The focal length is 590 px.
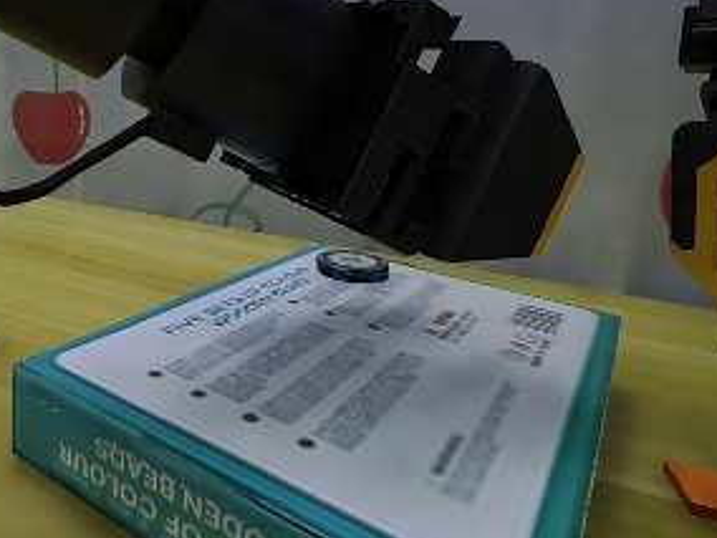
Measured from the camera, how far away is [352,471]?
16.7 cm

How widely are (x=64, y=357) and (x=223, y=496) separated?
0.084 m

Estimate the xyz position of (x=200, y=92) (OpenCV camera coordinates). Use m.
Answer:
(-0.041, -0.046, 0.143)

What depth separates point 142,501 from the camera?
0.170 m

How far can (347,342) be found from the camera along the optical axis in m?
0.244

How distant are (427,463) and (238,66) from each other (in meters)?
0.118

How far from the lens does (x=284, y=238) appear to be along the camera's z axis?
1.780ft

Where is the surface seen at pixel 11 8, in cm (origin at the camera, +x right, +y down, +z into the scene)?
(-7.8, -5.9, 11.4)

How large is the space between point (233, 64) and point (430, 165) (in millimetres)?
63

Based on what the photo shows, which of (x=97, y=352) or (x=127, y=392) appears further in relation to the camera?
(x=97, y=352)

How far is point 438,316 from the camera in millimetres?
285

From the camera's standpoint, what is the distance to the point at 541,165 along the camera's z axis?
178mm

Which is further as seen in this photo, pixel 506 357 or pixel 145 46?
pixel 506 357

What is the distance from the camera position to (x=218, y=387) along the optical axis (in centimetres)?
19.6

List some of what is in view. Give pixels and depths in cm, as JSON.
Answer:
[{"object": "orange square tile", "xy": [713, 498], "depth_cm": 24.3}]

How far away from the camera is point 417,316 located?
0.281 meters

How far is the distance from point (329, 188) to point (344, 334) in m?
0.106

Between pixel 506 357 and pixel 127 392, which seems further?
pixel 506 357
